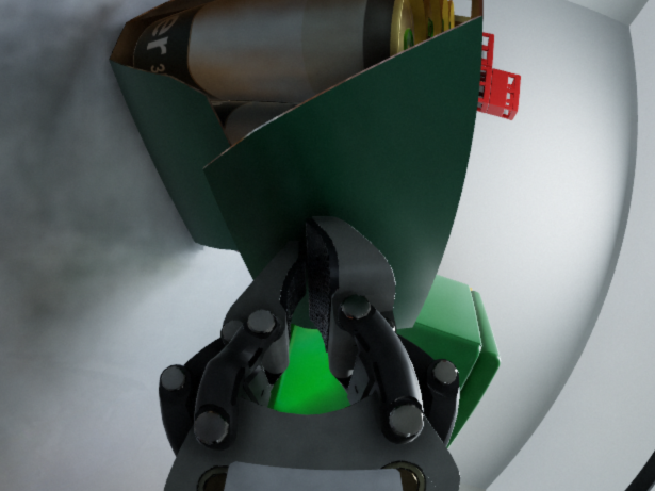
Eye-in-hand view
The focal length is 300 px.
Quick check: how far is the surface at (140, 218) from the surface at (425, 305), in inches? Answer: 28.9 in.
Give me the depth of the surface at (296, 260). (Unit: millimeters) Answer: 108 mm.
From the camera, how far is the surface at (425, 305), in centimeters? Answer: 76.9 cm.
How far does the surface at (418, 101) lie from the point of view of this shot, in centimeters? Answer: 7.2 cm.
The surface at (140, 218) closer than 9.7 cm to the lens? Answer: No.
